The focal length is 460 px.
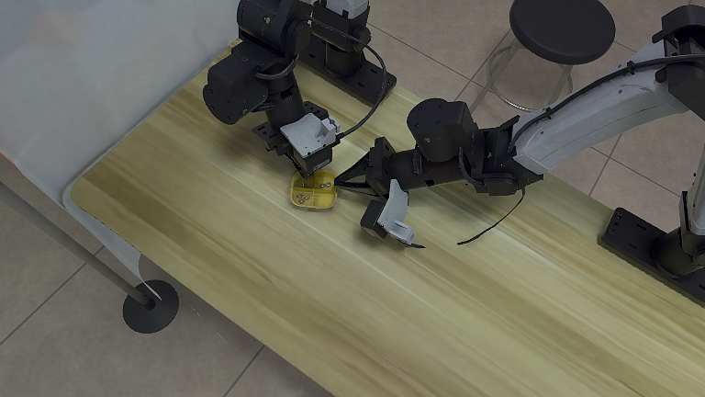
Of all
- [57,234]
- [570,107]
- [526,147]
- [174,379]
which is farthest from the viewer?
[174,379]

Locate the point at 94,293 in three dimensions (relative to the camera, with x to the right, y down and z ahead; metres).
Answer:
(-0.775, 0.285, 1.381)

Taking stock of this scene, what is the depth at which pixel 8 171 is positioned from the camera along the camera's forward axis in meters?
1.546

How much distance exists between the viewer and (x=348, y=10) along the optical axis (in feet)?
2.224

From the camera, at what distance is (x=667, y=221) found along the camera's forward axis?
5.332ft

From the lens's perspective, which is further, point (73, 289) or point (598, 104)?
point (73, 289)

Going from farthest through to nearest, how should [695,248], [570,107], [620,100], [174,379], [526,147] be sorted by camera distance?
[174,379]
[695,248]
[526,147]
[570,107]
[620,100]

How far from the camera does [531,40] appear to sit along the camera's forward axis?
1343 mm

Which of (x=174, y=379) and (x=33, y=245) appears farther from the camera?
(x=33, y=245)

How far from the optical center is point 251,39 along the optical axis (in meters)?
0.584

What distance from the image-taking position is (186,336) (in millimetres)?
1343

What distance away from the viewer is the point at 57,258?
4.666 ft

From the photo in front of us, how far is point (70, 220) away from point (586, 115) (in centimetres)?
153.7

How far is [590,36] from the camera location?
1.361 meters

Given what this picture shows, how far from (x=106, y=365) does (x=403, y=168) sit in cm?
112.9

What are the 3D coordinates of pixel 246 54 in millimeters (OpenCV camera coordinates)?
(-130, -176, 564)

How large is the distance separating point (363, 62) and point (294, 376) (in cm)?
91.0

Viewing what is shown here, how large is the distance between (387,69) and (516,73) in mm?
534

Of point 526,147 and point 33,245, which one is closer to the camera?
point 526,147

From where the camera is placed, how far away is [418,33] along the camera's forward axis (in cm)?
196.4

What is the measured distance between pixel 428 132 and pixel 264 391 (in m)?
1.024

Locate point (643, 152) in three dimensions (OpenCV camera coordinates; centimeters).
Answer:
(111.2, -17.7, 175.6)

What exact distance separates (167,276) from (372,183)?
40.28 inches
